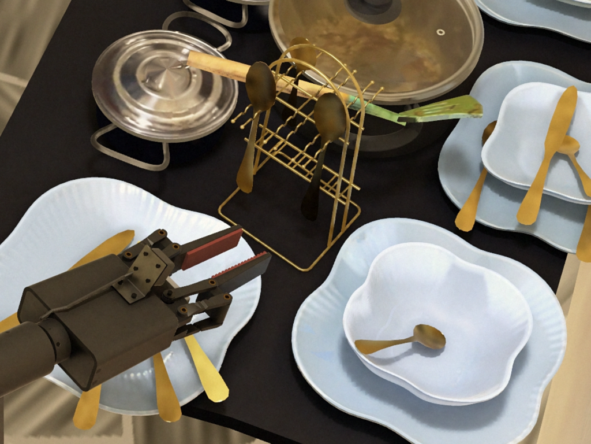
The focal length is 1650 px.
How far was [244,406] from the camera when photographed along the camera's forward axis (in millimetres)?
1562

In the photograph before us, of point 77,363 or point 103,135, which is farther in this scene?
point 103,135

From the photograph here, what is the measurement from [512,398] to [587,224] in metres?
0.239

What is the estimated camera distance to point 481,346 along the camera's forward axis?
162.9 cm

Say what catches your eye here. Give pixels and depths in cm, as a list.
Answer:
- gold cutlery rack (338, 182): 161.3 cm
- dark gold spoon (329, 104): 154.0 cm
- gold utensil (462, 219): 170.7 cm
- spatula (426, 114): 165.8 cm

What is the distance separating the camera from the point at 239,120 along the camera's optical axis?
1.782m

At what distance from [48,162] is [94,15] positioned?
0.723ft

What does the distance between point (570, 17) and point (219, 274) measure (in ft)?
2.274

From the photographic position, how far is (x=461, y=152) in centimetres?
178.4

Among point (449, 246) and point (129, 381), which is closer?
point (129, 381)

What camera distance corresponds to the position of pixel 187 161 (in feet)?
5.659

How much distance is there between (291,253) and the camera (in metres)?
1.681

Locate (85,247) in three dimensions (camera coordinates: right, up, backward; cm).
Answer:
(-21.0, -2.6, -164.5)

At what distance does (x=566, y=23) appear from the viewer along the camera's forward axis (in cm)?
193.4

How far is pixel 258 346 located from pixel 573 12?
2.050ft

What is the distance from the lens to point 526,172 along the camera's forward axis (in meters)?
1.780

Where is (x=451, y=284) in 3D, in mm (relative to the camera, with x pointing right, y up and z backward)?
(155, -62, -1642)

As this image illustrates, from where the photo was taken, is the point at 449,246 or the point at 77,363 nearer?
the point at 77,363
